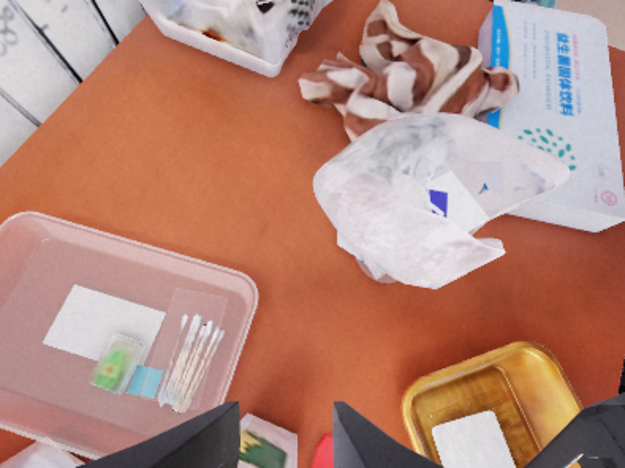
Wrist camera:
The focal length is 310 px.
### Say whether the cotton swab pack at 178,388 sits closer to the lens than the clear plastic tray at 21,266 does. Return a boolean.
True

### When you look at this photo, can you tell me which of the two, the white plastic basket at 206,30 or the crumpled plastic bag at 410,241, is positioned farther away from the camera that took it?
The white plastic basket.

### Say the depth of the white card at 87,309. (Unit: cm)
29.5 cm.

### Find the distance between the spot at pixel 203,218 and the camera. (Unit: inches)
13.3 in.

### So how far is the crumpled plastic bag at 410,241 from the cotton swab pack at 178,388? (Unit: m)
0.233 m.

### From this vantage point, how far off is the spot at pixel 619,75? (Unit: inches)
17.3 in.

